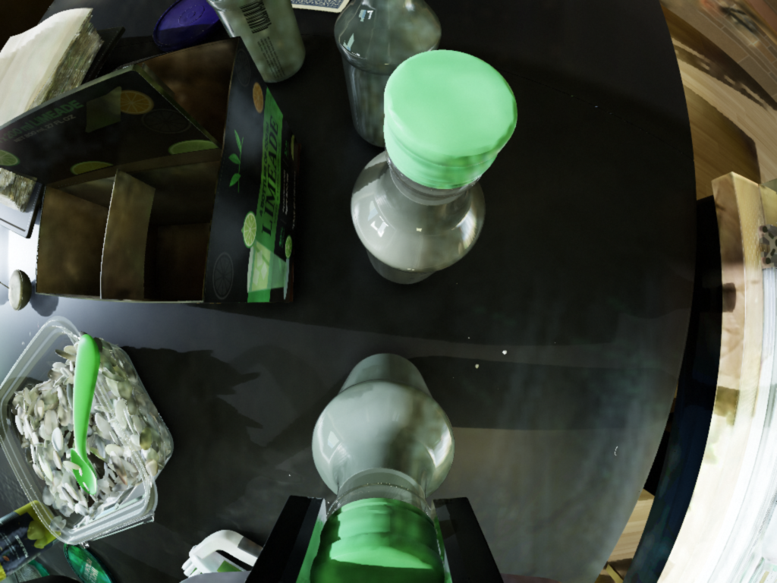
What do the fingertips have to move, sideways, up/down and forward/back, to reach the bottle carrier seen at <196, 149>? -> Roughly 7 cm left, 11 cm up and 3 cm forward.
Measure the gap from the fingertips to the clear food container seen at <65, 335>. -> The fingertips are 24 cm from the clear food container seen at <65, 335>.
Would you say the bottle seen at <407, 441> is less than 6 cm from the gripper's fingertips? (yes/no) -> Yes
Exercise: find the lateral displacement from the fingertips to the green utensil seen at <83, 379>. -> Estimate: 17 cm left.
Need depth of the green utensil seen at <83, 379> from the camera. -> About 14 cm from the camera.
